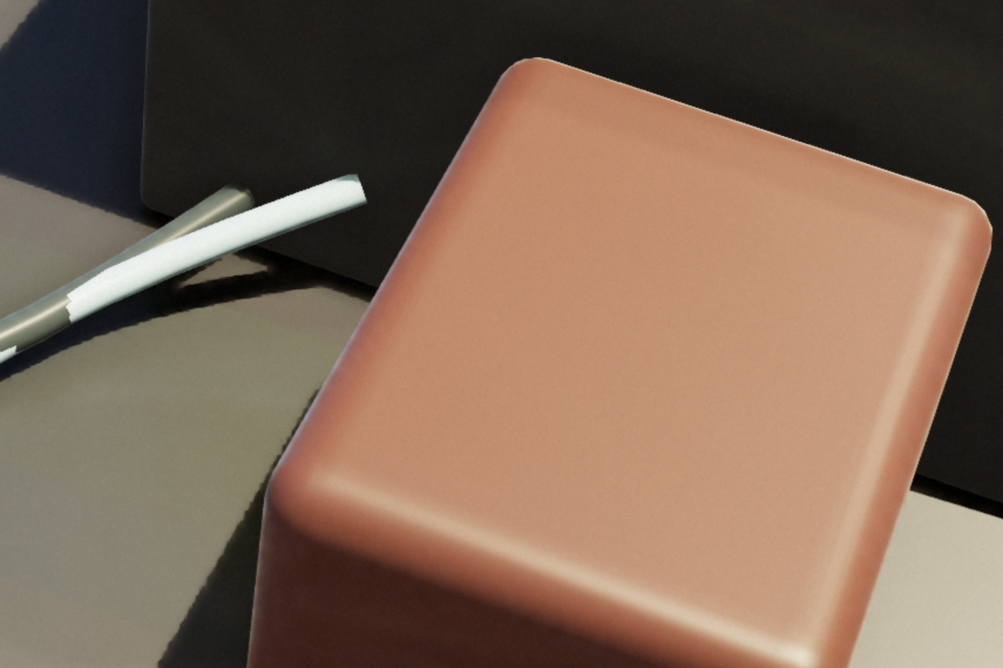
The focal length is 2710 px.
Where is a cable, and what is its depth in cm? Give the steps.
Location: (277, 215)
Edges: (70, 302), (361, 184)
Size in pixels = sqrt((361 - 70)**2 + (302 - 184)**2) = 314 px
Physical size ~ 5.1 cm
Distance from the camera = focal length * physical size / size in pixels = 2710 * 5.1 / 314 = 44.0 cm
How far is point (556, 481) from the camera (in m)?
0.328
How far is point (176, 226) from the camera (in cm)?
44.5
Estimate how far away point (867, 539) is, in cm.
32.8
